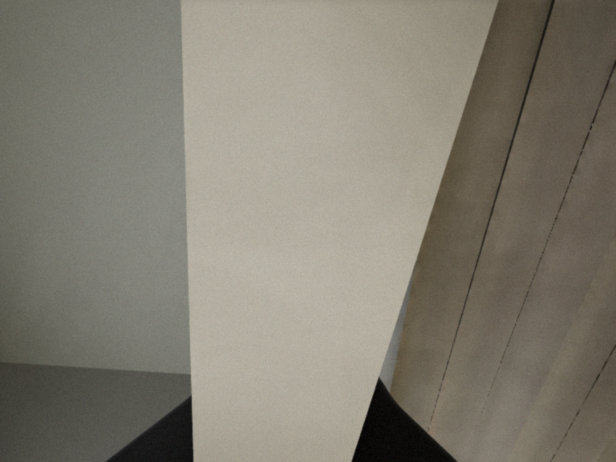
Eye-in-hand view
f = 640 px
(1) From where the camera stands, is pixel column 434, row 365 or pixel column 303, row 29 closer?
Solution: pixel column 303, row 29
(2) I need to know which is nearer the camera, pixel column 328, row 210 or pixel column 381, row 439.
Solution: pixel column 328, row 210
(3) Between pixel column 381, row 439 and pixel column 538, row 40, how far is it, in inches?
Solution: 2 inches
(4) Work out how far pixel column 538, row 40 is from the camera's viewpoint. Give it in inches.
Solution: 3 inches
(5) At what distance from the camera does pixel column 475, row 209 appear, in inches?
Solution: 4 inches
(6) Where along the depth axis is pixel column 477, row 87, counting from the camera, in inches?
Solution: 4 inches
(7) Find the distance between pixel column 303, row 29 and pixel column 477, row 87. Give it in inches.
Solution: 3 inches
